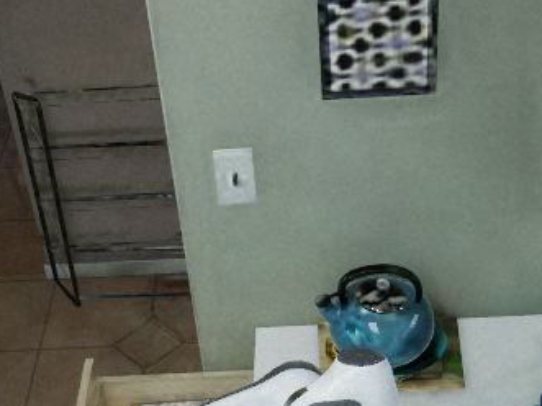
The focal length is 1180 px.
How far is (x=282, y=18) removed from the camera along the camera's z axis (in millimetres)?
2020

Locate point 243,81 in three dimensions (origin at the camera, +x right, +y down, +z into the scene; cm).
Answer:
(-4.9, -21.6, 209.6)

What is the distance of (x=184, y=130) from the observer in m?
2.161

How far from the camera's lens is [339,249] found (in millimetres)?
2324

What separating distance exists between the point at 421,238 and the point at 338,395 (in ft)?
2.264

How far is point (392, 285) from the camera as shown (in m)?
2.279

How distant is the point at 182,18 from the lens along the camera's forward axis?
202.4cm

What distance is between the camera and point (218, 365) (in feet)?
8.277

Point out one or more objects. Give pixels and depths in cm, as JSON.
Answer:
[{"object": "kettle lid", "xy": [372, 290], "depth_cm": 225.8}, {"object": "blue kettle", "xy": [344, 323], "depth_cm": 224.6}, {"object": "wooden board", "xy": [454, 375], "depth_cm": 228.1}]

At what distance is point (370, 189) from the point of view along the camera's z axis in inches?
87.93

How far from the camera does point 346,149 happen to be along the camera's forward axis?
2180 mm

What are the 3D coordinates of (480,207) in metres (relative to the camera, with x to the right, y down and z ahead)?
(0.404, 0.008, 2.255)

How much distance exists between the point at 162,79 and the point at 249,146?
0.208 meters
